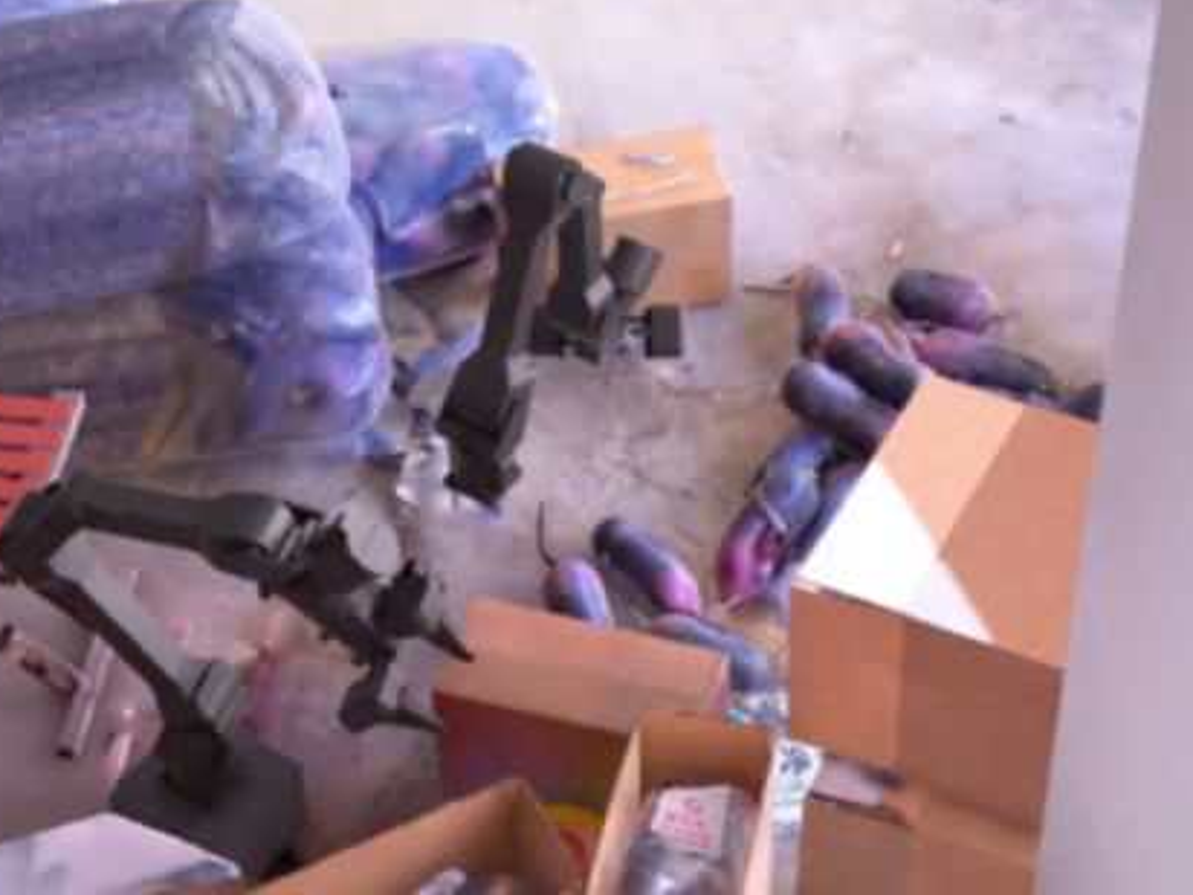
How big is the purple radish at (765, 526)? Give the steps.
Physical size ≈ 17.5 cm
Opposite edges: (721, 590), (807, 466)
Apparent size = √((807 - 721)² + (590 - 466)²) = 151 px
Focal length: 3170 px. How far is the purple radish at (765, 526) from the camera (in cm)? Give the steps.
Distance from the camera = focal length × physical size / apparent size = 3170 × 17.5 / 151 = 367.4 cm
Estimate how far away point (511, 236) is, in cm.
335.4
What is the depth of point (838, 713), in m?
2.79
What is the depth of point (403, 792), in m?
3.28
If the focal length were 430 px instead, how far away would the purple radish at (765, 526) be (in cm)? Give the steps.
Distance from the camera = focal length × physical size / apparent size = 430 × 17.5 / 151 = 49.8 cm
